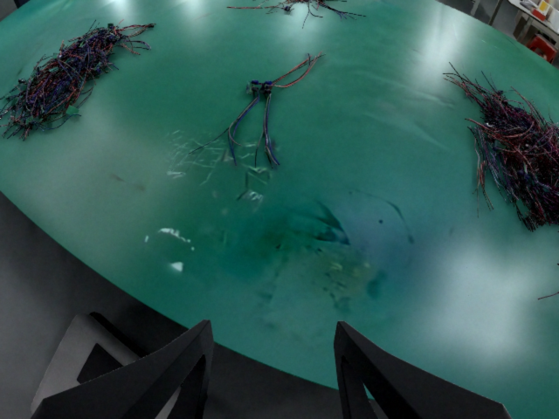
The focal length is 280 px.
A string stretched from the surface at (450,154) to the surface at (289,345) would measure 33.8 cm.
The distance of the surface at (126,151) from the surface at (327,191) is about 27.7 cm.
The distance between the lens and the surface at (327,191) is 31.8 cm.
